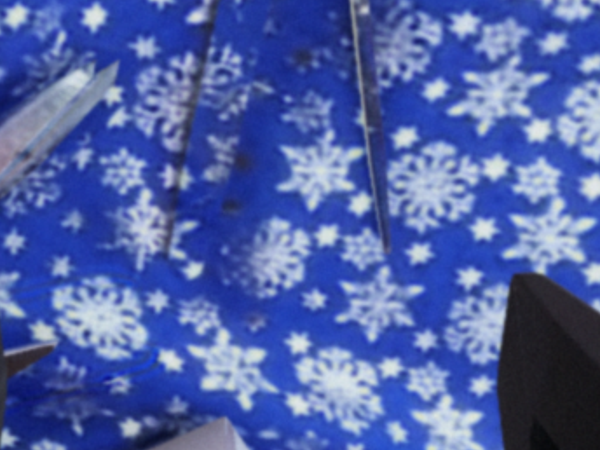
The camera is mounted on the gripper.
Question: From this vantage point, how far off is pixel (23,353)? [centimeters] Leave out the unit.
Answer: 33.4

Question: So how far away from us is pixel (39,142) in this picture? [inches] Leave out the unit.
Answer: 12.5

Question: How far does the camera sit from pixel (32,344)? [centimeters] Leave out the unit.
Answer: 33.5

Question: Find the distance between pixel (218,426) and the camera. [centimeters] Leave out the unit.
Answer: 35.8

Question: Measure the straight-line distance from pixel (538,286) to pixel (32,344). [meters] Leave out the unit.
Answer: 0.247

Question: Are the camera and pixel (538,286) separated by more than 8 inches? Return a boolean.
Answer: false

